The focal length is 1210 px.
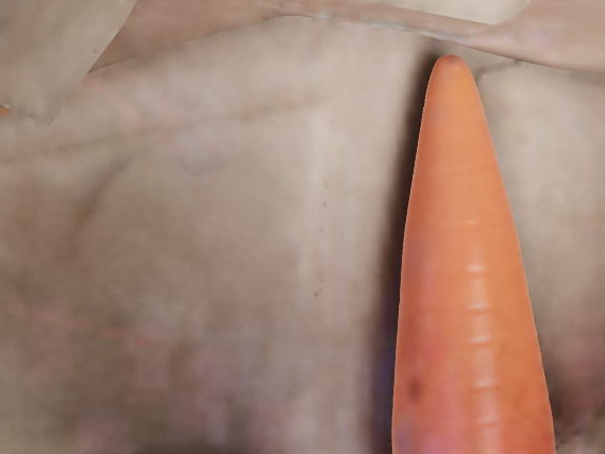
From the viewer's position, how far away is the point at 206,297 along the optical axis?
0.220 m

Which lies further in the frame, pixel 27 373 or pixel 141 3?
pixel 27 373

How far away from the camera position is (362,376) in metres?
0.228

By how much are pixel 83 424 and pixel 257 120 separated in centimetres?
6.3

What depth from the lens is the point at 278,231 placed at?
8.67 inches

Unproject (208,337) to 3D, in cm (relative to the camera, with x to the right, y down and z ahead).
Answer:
(-1.7, 2.0, 22.1)

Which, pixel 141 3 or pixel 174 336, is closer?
pixel 141 3

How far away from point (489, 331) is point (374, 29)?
0.190 feet

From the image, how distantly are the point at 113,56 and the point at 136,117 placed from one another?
11 mm

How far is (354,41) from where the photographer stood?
0.217 m

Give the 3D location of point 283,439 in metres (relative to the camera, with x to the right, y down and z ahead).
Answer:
(-0.004, 0.040, 0.227)

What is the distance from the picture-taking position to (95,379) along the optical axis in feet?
0.720

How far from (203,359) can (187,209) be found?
0.028 metres

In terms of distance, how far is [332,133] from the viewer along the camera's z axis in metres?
0.219

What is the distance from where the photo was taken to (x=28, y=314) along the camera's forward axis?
215mm

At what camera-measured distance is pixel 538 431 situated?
0.207 m
